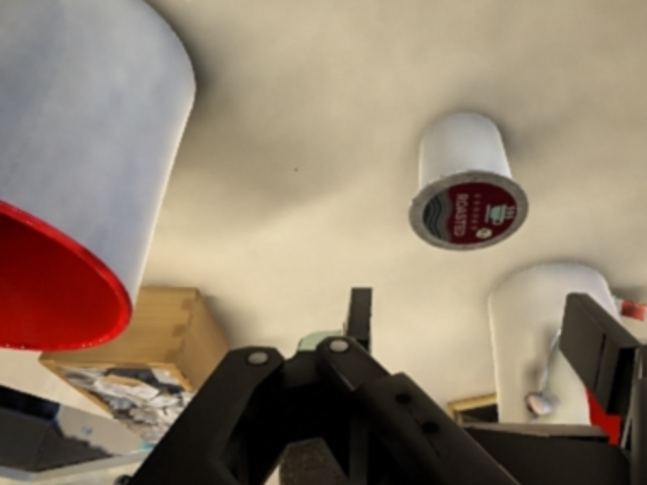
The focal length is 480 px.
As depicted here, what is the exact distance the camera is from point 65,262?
200mm

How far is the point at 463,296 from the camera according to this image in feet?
1.088

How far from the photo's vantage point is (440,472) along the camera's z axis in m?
0.069

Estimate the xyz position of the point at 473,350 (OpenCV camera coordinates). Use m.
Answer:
(0.131, 0.094, 0.396)

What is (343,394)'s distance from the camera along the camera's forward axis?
9.9 cm

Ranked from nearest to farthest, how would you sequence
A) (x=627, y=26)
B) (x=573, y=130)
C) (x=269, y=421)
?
1. (x=269, y=421)
2. (x=627, y=26)
3. (x=573, y=130)

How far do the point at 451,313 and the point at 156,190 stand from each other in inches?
9.73

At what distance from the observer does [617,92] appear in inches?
7.64

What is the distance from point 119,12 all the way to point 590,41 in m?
0.176

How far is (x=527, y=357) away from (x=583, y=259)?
7.7 centimetres

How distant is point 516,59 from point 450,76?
0.090 feet

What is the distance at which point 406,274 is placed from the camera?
31.8cm

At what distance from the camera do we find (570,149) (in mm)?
221

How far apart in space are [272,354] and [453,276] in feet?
0.734

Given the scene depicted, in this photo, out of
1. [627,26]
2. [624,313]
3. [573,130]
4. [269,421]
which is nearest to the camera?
[269,421]

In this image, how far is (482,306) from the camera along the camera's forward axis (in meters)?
0.340

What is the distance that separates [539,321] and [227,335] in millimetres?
256

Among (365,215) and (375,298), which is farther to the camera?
(375,298)

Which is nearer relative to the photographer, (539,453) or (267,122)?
(539,453)

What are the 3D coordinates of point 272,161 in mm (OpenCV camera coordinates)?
(-24, -41, 251)

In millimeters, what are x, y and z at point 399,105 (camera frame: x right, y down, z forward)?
(35, -62, 215)

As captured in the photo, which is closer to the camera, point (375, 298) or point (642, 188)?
point (642, 188)

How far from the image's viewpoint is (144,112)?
0.171 m
